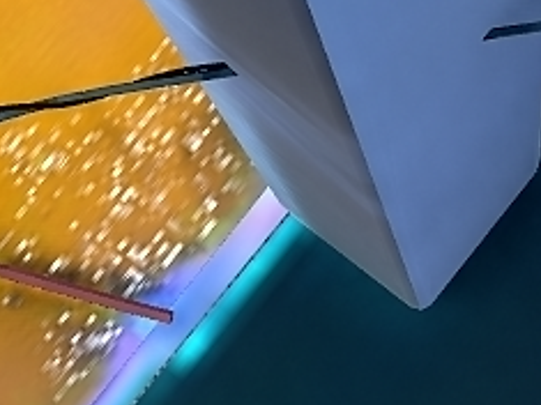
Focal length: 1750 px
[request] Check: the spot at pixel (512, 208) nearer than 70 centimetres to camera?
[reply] Yep.
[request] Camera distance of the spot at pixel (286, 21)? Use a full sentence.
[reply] Relative to the camera, the spot at pixel (286, 21) sits at a depth of 17.2 centimetres.
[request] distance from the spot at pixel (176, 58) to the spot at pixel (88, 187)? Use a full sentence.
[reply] distance from the spot at pixel (176, 58) to the spot at pixel (88, 187) is roughly 3.4 centimetres
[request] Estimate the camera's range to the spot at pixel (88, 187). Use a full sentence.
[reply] From the viewpoint of this photo, the spot at pixel (88, 187) is 38.0 centimetres away.
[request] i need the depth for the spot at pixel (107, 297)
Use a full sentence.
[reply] As far as I can tell, the spot at pixel (107, 297) is 37.0 centimetres from the camera.
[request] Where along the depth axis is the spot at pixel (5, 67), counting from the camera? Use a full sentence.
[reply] From the viewpoint of this photo, the spot at pixel (5, 67) is 38.8 centimetres away.
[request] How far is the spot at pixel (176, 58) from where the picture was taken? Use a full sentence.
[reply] In this image, the depth of the spot at pixel (176, 58) is roughly 38.3 centimetres.
